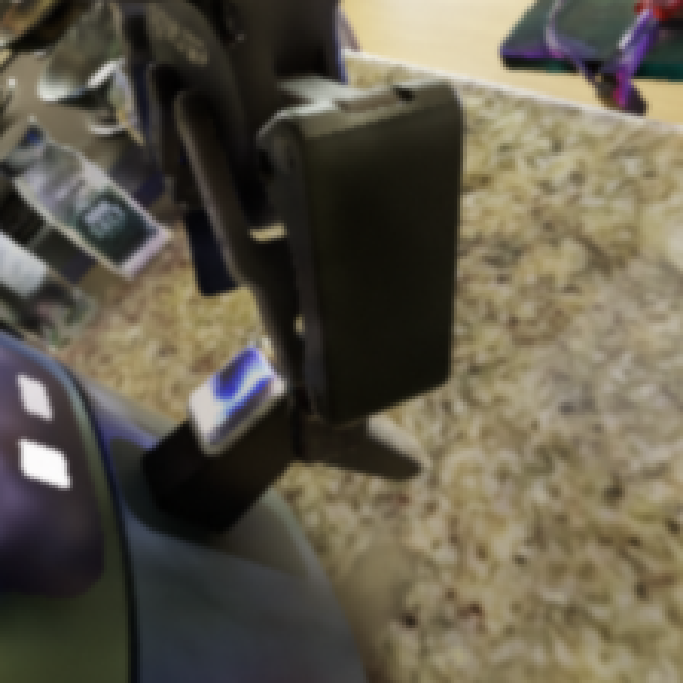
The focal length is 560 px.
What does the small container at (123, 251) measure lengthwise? 5.3 inches
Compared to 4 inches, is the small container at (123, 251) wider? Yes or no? no
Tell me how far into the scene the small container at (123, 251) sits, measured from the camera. 21.9 inches
